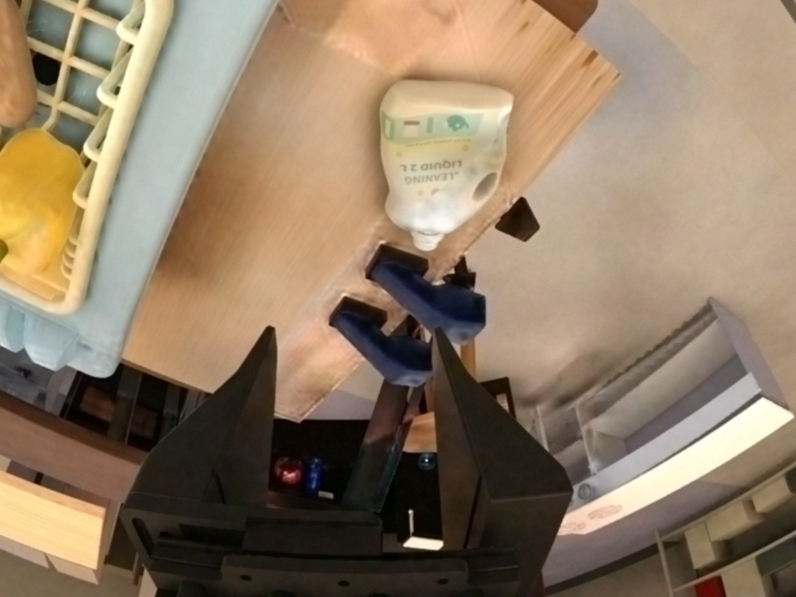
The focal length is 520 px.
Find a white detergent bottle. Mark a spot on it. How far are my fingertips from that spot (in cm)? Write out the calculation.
Where the fingertips would meet: at (354, 341), depth ≈ 17.7 cm
White detergent bottle: at (452, 141), depth ≈ 23.4 cm
Ahead = object depth - fingertip depth = 23.4 - 17.7 = 5.7 cm
Right of the fingertips ≈ 4.4 cm
Down from the fingertips ≈ -7.9 cm
Distance = √(ahead² + right² + down²) = √(5.7² + 4.4² + (-7.9)²) = 10.7 cm
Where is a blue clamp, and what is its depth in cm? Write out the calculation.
Pixel: (393, 364)
Edge pixels: (345, 296), (430, 377)
Apparent span = √((430 - 345)² + (377 - 296)²) = 117 px
Actual span ≈ 7.7 cm
Distance = focal length × actual span / apparent span = 520 × 7.7 / 117 = 34.2 cm
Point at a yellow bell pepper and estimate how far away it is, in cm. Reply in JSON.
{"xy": [29, 171], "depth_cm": 18.2}
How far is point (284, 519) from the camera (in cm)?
9.7
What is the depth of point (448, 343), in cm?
16.3
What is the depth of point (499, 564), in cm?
9.1
